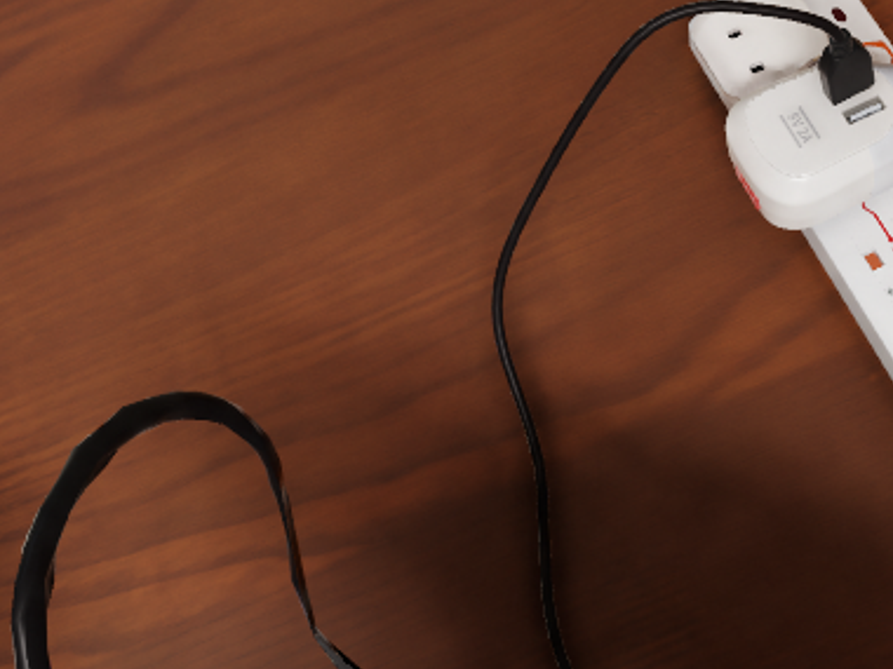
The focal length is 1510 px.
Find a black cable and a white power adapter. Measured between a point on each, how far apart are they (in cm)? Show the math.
Black cable: at (515, 228), depth ≈ 54.0 cm
White power adapter: at (779, 160), depth ≈ 52.8 cm
Gap in the image plane ≈ 9.3 cm
Depth gap = 54.0 - 52.8 = 1.2 cm
Distance = √(gap in the image plane² + depth gap²) = √(9.3² + 1.2²) = 9.4 cm
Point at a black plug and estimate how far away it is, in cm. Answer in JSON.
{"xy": [854, 73], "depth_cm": 51.7}
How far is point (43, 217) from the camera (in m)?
0.674
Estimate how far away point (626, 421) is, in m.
0.561
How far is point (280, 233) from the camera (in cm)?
63.7
